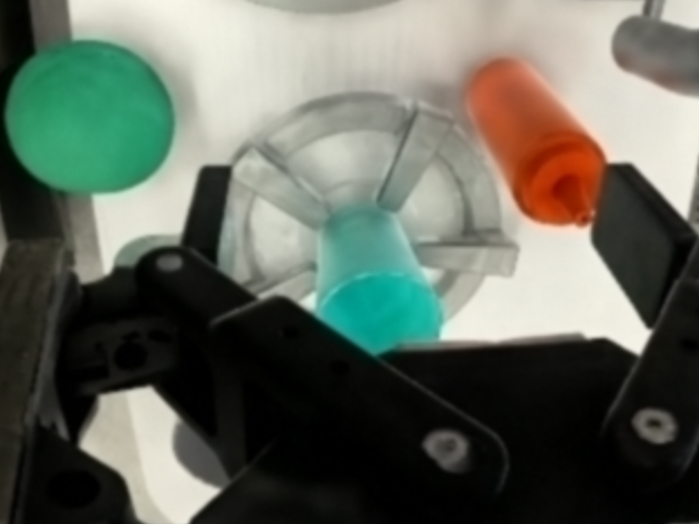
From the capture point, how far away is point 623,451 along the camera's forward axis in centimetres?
7.7

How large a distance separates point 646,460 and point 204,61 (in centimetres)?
25.4

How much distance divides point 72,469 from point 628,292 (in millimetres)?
119

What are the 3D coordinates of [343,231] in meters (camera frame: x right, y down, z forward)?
(-0.002, -0.012, 0.291)

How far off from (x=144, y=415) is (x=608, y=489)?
341 millimetres

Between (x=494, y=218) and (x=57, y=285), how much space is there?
0.818 feet

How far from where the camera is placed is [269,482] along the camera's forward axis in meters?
0.08

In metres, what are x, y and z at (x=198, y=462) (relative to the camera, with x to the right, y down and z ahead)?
(-0.072, 0.102, 0.341)

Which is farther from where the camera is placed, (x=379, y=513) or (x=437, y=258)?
(x=437, y=258)

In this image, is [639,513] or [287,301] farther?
[287,301]

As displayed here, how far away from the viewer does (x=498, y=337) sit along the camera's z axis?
0.37 metres

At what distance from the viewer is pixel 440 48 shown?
293mm

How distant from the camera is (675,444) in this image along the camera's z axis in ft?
0.25

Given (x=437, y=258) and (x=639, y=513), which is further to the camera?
(x=437, y=258)

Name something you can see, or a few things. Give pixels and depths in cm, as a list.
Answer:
- ketchup bottle [518,95]: 25.9 cm
- green ball [63,108]: 23.4 cm

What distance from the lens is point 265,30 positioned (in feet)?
0.92

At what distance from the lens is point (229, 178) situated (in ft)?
0.48

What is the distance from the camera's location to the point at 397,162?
290mm
